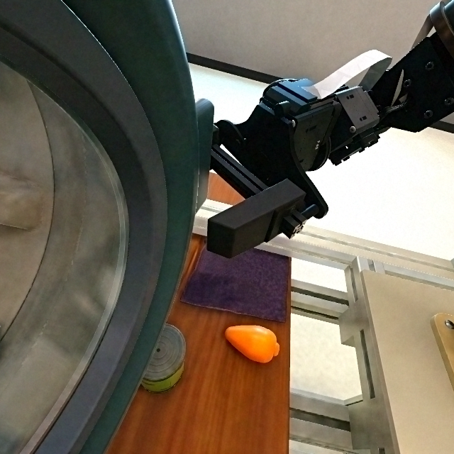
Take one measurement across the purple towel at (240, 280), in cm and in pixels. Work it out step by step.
Physical size ~ 12.2 cm
Opposite edges: (193, 270), (287, 291)
Size in the image = sqrt((287 - 193)**2 + (291 - 270)**2) = 96 px
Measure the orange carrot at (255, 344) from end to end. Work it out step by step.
Physical size ~ 4.8 cm
Opposite edges: (231, 344), (278, 344)
Size in the image = 278 - 231 = 47 px
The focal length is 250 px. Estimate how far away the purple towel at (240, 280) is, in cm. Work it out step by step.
Distance = focal length * physical size / size in the image = 250 * 12.2 / 96 = 31.8 cm
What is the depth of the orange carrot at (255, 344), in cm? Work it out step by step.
Distance = focal length * physical size / size in the image = 250 * 4.8 / 47 = 25.5 cm
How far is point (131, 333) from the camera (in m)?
0.125
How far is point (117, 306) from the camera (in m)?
0.125
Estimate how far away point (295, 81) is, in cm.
14.8
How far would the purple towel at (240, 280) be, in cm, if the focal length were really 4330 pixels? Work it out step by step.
Distance = focal length * physical size / size in the image = 4330 * 12.2 / 96 = 550.3 cm
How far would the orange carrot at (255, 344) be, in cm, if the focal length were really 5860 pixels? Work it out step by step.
Distance = focal length * physical size / size in the image = 5860 * 4.8 / 47 = 598.5 cm
